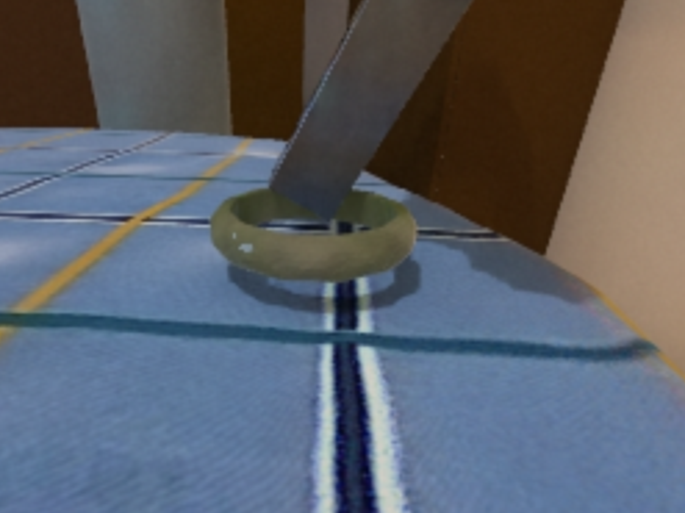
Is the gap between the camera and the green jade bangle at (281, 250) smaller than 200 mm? yes
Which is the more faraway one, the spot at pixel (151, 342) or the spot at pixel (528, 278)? the spot at pixel (528, 278)
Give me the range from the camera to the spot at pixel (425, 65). 132 mm
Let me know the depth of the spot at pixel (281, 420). 77 mm
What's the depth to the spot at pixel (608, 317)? 124 mm
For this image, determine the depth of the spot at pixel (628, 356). 107 mm
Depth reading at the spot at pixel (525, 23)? 955 mm
